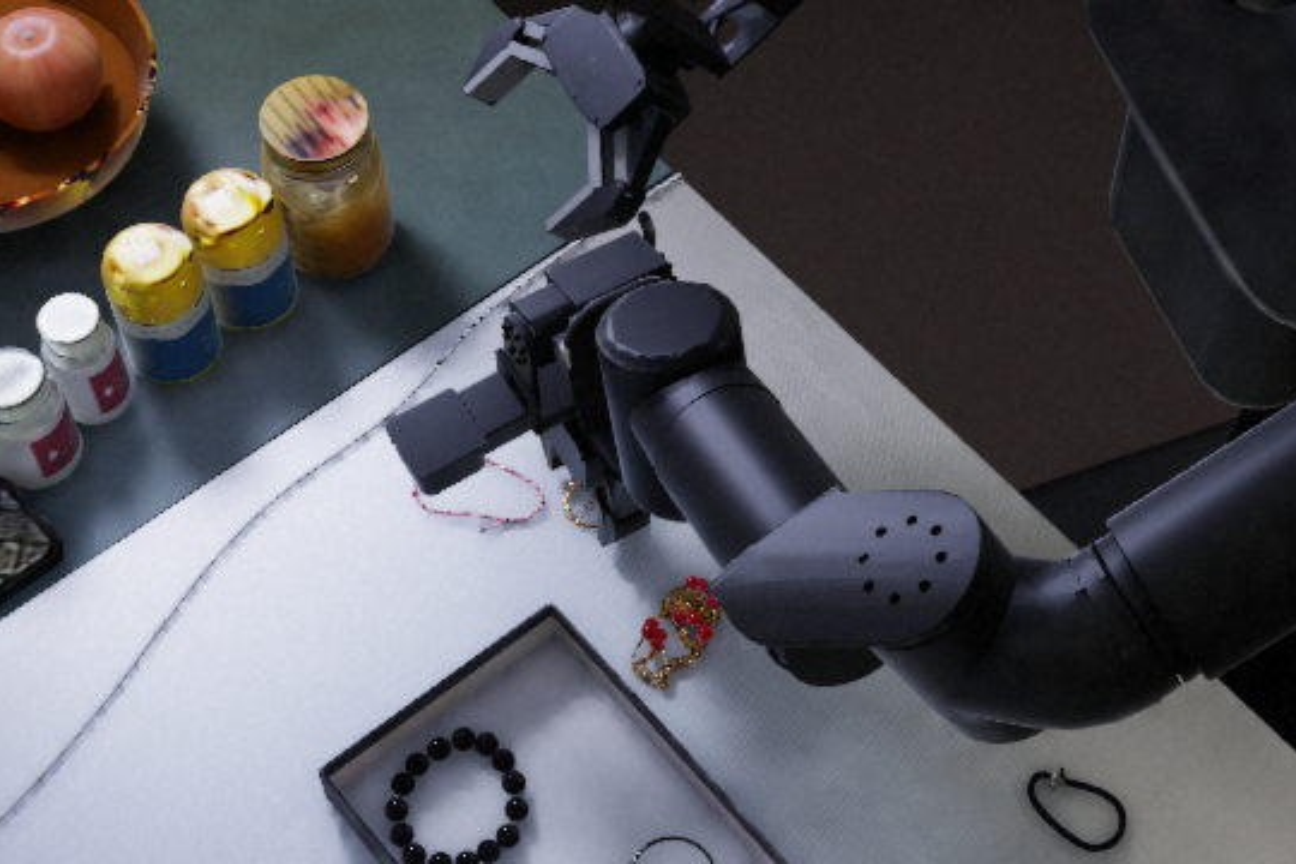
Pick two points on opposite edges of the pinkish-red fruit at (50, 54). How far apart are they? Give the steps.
Physical span: about 7.9 cm
Edge pixels: (50, 9), (50, 129)
Apparent span = 129 - 9 = 120 px
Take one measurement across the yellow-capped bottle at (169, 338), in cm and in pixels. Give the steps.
Physical span: about 6.1 cm
Edge pixels: (127, 350), (218, 325)
Apparent span = sqrt((218 - 127)^2 + (350 - 325)^2) = 94 px
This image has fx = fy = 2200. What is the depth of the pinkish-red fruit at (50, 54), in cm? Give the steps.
Distance = focal length * physical span / apparent span = 2200 * 7.9 / 120 = 144.8 cm
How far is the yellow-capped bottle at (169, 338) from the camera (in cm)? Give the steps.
Distance = focal length * physical span / apparent span = 2200 * 6.1 / 94 = 142.8 cm
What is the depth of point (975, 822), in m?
1.349
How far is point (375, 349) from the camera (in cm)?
150.4
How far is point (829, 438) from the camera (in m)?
1.487
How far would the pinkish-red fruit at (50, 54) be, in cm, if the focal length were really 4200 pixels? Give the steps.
Distance = focal length * physical span / apparent span = 4200 * 7.9 / 120 = 276.5 cm
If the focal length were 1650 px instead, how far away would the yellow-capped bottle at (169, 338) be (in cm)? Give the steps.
Distance = focal length * physical span / apparent span = 1650 * 6.1 / 94 = 107.1 cm
